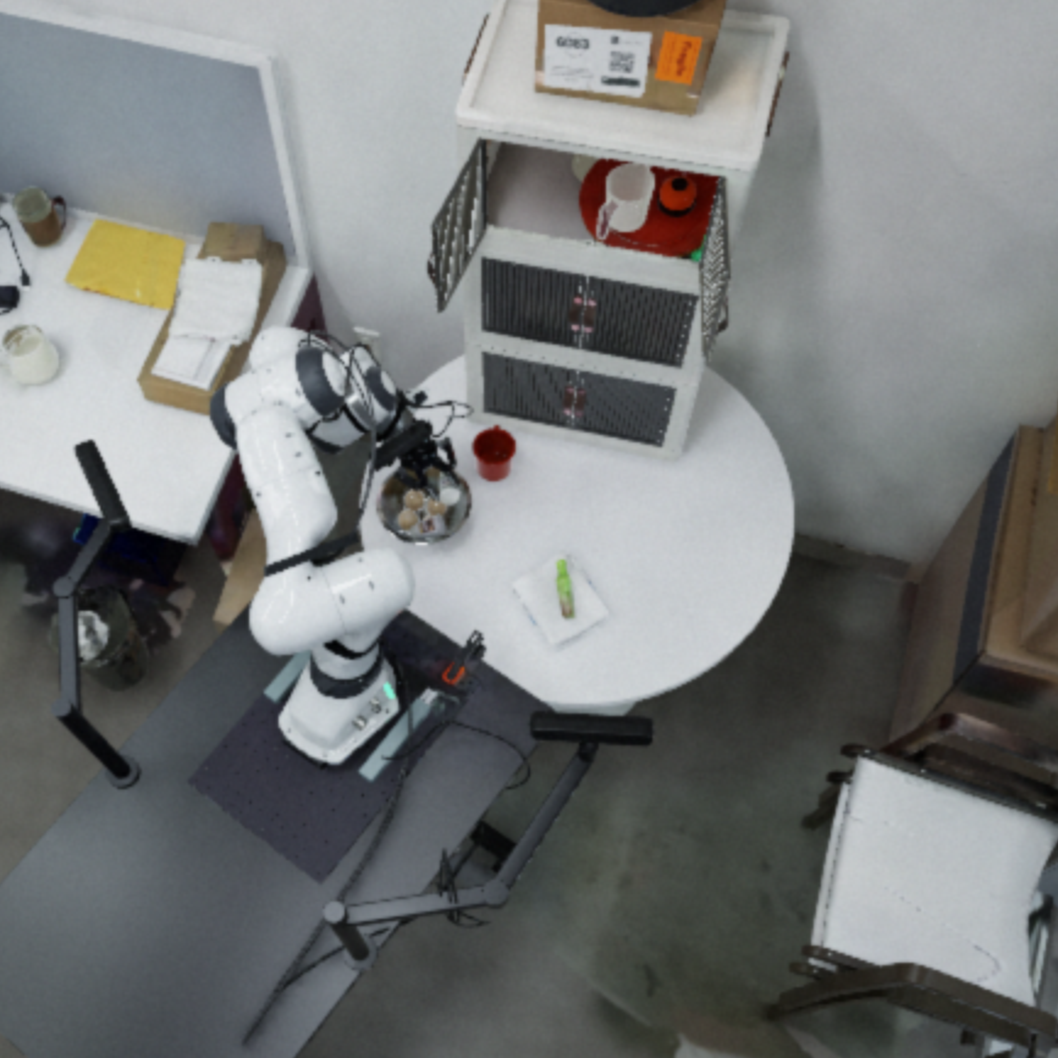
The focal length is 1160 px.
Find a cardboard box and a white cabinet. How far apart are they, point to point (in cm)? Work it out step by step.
Cardboard box: pixel (580, 52), depth ≈ 171.7 cm
White cabinet: pixel (504, 172), depth ≈ 210.8 cm
Gap across the image ≈ 7.7 cm
Depth gap = 210.8 - 171.7 = 39.1 cm
Straight-line distance = √(gap across the image² + depth gap²) = √(7.7² + 39.1²) = 39.9 cm
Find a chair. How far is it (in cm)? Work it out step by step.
Position in the image: (907, 902)
Edge pixels: (980, 1011), (1044, 745)
Span in the image = √((1044 - 980)² + (1011 - 745)²) = 274 px
Actual span ≈ 52.5 cm
Depth = focal length × actual span / span in the image = 1160 × 52.5 / 274 = 222.3 cm
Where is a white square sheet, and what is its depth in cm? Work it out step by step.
Position in the image: (555, 631)
Edge pixels: (539, 567), (584, 637)
Span in the image = √((584 - 539)² + (637 - 567)²) = 83 px
Actual span ≈ 17.5 cm
Depth = focal length × actual span / span in the image = 1160 × 17.5 / 83 = 244.6 cm
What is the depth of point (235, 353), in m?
2.584
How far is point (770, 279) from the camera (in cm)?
233.9
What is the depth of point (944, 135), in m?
1.927
